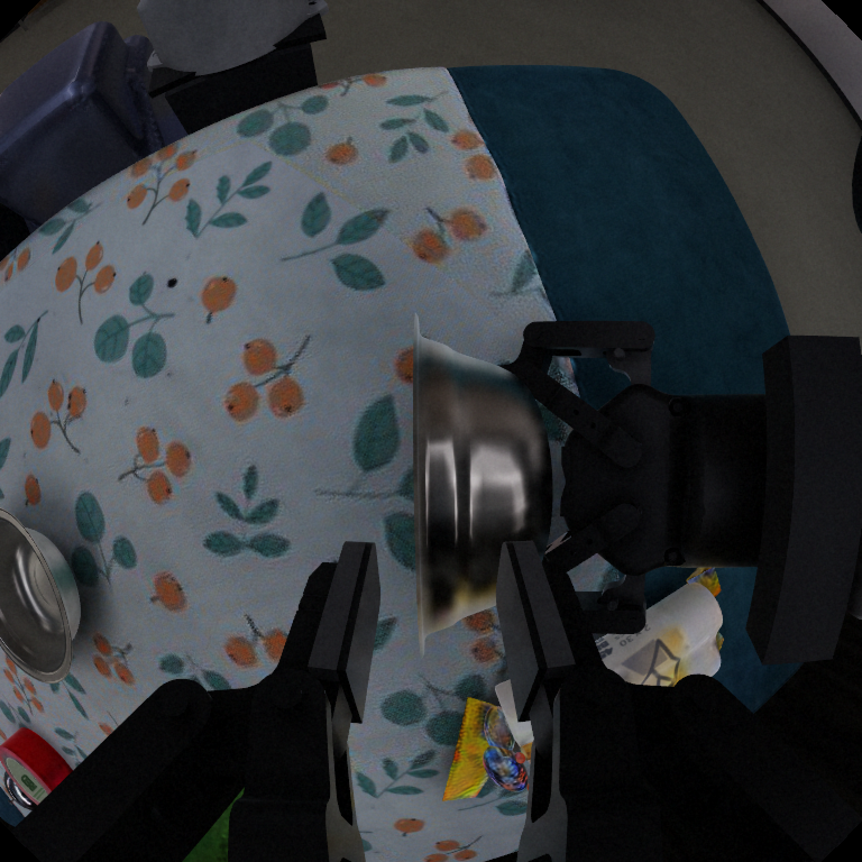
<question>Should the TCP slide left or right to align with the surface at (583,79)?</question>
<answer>right</answer>
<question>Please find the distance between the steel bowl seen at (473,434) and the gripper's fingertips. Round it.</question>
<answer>about 0.04 meters</answer>
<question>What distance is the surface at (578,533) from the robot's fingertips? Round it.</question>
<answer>about 0.09 meters</answer>
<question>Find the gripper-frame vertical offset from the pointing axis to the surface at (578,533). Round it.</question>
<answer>down: 0.03 meters</answer>
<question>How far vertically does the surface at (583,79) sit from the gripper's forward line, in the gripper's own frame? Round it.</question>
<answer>up: 0.27 meters</answer>
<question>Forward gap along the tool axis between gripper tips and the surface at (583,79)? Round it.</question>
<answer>about 0.29 meters</answer>
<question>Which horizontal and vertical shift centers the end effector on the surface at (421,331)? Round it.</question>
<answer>left: 0.01 meters and up: 0.03 meters</answer>
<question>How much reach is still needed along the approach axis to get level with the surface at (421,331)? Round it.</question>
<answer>about 0.17 meters</answer>
